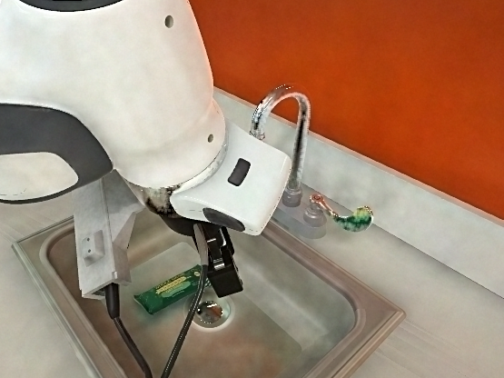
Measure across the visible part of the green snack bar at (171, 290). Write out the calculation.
True size: about 3.9 cm
Endpoints: (166, 280), (176, 301)
Size in the image = sqrt((176 - 166)^2 + (301 - 280)^2) = 23 px
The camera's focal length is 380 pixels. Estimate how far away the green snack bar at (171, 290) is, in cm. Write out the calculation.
Distance = focal length * true size / size in the image = 380 * 3.9 / 23 = 64.4 cm
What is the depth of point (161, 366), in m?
0.57
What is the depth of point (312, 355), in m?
0.58
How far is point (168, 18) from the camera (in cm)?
17.8
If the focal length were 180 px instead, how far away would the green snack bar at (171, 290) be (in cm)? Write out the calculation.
Distance = focal length * true size / size in the image = 180 * 3.9 / 23 = 30.5 cm
